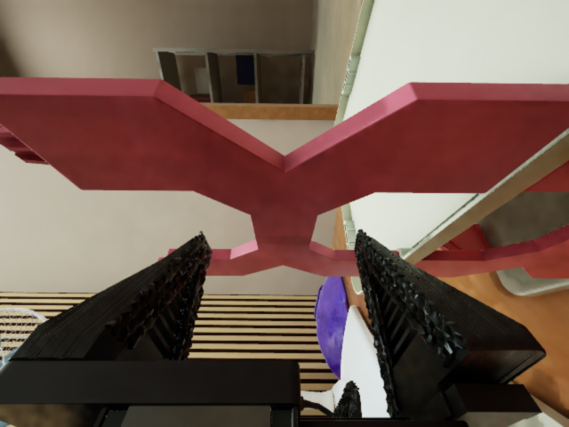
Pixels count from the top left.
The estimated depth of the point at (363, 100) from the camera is 28.0 cm.
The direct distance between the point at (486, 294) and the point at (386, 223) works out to 23.1 cm.
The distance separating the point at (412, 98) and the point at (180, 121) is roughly 6.3 cm.
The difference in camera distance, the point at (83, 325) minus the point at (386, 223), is -15.0 cm.
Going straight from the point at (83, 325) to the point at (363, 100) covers 30.9 cm.
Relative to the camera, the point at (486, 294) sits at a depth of 31.8 cm.
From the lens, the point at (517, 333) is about 6.0 cm away.
